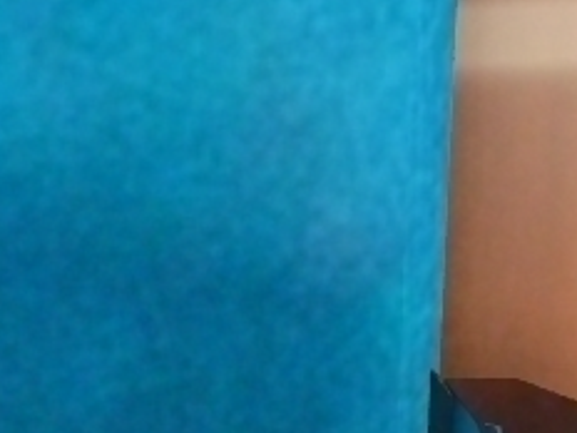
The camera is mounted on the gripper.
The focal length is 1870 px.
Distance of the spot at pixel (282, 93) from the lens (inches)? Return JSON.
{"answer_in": 5.0}
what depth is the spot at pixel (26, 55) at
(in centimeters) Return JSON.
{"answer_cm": 11.9}
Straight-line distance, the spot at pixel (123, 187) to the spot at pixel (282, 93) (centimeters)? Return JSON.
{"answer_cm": 1.2}
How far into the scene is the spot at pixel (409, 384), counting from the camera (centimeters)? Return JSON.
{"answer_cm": 13.9}
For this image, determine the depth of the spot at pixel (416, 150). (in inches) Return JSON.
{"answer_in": 5.2}
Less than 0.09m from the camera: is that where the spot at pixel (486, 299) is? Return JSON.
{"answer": false}
